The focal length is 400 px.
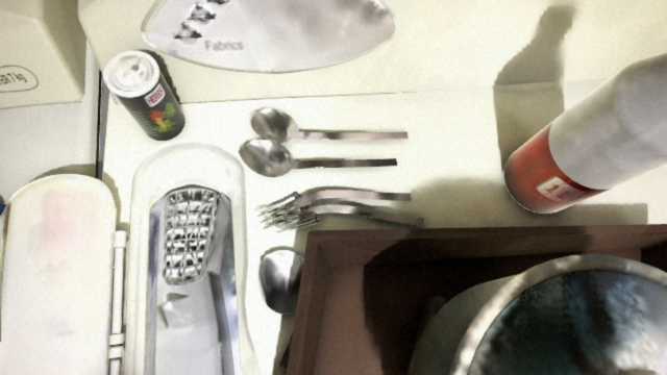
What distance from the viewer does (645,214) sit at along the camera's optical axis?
16.31 inches

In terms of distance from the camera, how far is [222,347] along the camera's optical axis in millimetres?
385

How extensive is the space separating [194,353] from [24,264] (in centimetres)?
16.3

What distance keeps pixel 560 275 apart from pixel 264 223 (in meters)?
0.251

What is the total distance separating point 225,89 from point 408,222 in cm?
22.9

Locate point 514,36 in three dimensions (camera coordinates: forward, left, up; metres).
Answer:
(0.412, -0.184, 0.154)

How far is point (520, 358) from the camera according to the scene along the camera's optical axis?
0.683 feet

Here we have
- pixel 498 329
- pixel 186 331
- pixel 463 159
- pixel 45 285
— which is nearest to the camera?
pixel 498 329

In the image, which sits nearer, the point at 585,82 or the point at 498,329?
the point at 498,329

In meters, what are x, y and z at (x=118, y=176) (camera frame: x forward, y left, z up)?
(0.393, 0.209, 0.011)

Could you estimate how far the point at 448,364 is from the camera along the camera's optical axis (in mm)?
228

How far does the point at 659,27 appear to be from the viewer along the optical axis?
16.74 inches

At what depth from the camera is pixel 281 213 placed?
1.276 feet

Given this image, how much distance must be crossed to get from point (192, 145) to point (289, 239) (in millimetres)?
140

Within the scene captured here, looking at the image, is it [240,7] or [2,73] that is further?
[2,73]

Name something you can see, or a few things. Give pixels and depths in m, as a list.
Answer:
- bottle (615,143): 0.277 m
- small black can (149,111): 0.355 m
- metal fork (393,197): 0.401 m

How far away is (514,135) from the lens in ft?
1.421

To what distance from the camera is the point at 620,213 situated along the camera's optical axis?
16.26 inches
